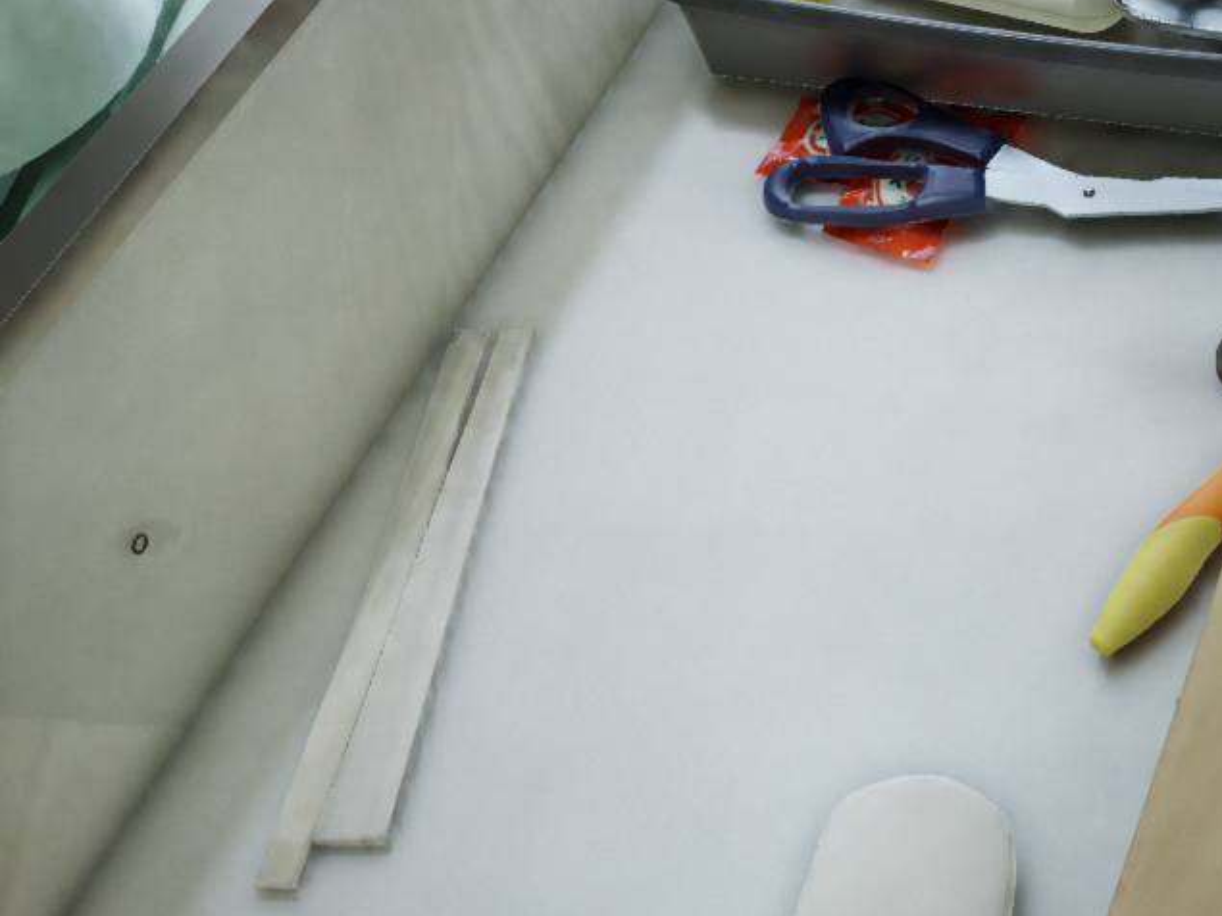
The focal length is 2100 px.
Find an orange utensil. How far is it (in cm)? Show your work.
Pixel: (1190, 524)
Opposite edges: (1160, 522), (1206, 557)
Size in pixels = √((1206 − 1160)² + (557 − 522)²) = 58 px
Real size ≈ 1.6 cm
Distance from the camera = focal length × real size / size in pixels = 2100 × 1.6 / 58 = 57.9 cm
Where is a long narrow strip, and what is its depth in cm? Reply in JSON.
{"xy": [385, 595], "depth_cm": 63.7}
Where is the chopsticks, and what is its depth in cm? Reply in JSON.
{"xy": [430, 584], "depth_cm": 63.5}
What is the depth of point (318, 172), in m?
0.638
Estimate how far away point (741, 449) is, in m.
0.655
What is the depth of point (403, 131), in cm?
67.5
